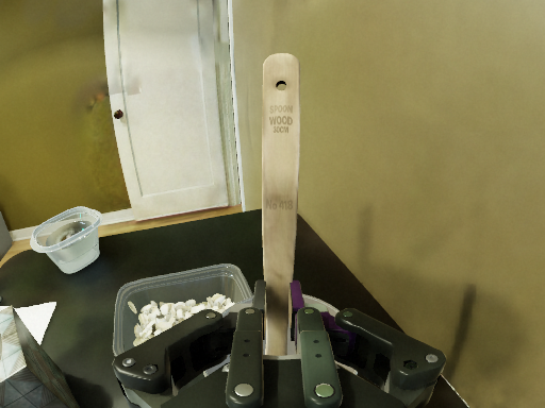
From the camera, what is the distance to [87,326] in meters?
0.35

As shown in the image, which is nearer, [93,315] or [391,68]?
[391,68]

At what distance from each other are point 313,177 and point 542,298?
47.3cm

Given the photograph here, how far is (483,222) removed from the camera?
210 millimetres

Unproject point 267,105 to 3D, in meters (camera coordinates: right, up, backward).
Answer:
(-0.003, 0.056, -0.152)

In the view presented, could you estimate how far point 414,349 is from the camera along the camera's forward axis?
92mm

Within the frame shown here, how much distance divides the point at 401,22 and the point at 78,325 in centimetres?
62.7

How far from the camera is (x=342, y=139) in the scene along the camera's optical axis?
44.1 centimetres

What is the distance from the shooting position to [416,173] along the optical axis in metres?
0.29

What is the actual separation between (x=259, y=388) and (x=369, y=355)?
5.9 cm

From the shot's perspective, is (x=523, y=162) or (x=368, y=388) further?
(x=523, y=162)

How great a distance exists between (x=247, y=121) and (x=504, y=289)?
1.04 m

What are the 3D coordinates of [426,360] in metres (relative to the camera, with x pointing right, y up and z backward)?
(0.059, -0.060, -0.084)

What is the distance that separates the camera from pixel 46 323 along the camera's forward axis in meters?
0.34

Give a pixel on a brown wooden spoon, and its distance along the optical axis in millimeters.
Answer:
(278,170), 158 millimeters

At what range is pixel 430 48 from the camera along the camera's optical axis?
225mm

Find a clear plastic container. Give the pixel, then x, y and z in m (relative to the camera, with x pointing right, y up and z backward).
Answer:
(70,259), at (-0.401, -0.111, -0.448)

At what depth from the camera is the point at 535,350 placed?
14.5cm

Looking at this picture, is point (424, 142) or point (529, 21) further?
point (424, 142)
